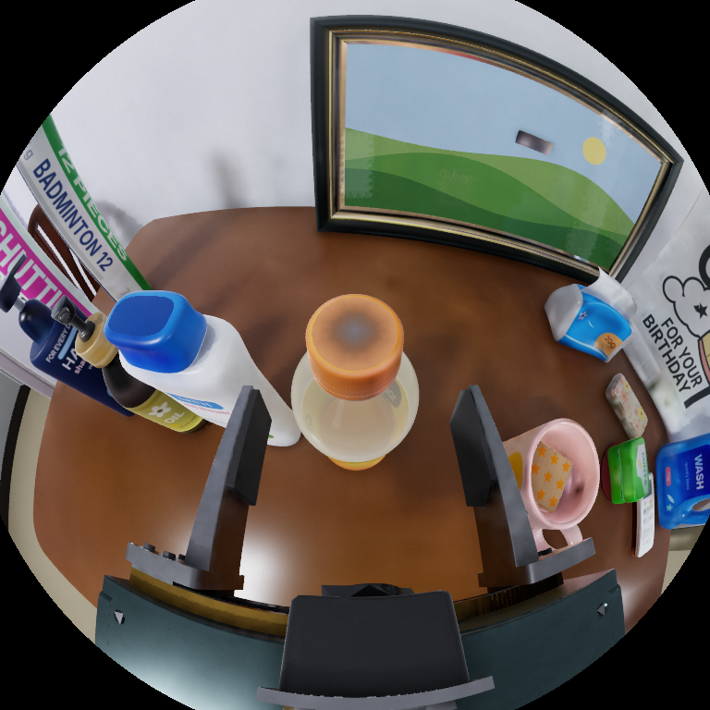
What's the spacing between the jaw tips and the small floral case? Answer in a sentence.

It's 42.5 cm.

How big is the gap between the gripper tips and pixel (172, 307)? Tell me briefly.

9.0 cm away.

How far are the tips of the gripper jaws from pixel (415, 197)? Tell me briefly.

My estimate: 37.3 cm.

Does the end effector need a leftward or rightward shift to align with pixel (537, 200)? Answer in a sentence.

That's right.

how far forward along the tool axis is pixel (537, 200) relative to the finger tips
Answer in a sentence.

That'd be 32.9 cm.

